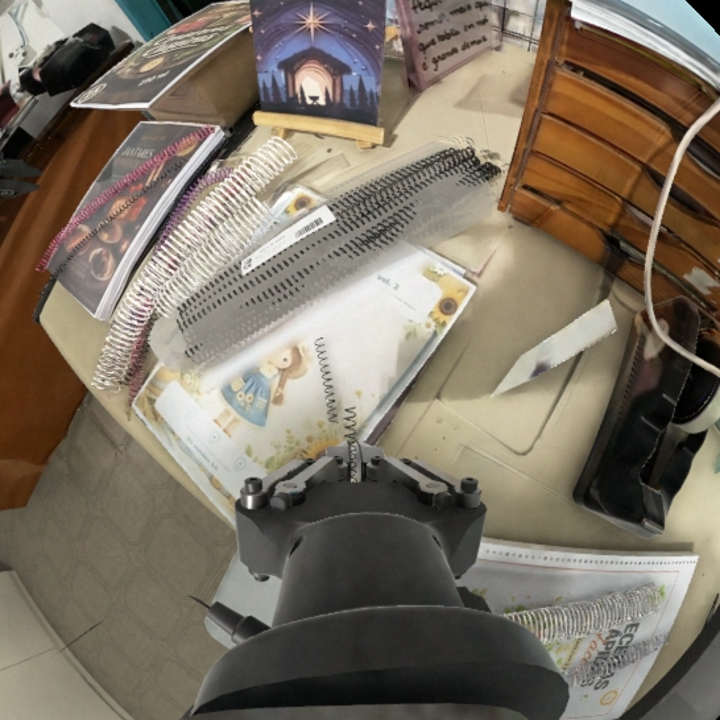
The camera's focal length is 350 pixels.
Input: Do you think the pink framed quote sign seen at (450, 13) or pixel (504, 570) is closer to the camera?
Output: pixel (504, 570)
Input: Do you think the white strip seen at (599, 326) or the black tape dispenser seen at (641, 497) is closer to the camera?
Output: black tape dispenser
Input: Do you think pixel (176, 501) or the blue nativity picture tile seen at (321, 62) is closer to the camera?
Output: blue nativity picture tile seen at (321, 62)
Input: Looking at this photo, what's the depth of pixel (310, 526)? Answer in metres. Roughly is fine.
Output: 0.09
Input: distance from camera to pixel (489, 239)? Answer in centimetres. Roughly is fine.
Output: 32
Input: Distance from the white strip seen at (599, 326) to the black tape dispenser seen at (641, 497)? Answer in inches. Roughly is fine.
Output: 6
